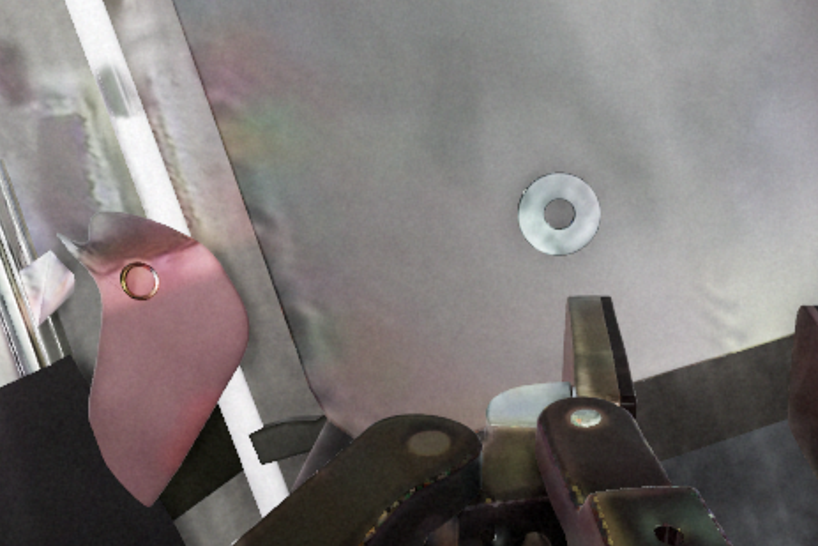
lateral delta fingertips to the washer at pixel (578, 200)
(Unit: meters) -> 0.015m left.
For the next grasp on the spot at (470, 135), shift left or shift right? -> Looks like left.
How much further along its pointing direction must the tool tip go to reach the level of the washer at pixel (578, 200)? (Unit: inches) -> I'd say 2.7in.
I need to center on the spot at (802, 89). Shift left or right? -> I'm going with right.
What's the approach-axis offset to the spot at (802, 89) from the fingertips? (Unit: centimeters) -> Still 7.7cm.
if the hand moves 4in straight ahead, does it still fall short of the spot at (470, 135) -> Nope.
